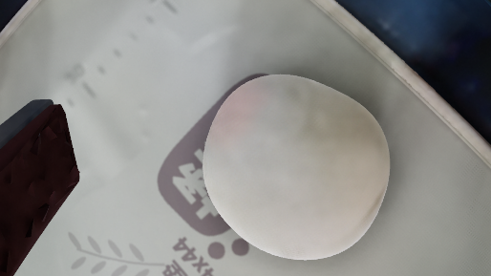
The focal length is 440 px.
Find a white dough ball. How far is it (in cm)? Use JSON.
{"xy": [295, 159], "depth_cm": 12.9}
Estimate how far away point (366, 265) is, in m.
0.159
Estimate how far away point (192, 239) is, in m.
0.161
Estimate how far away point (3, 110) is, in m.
0.168
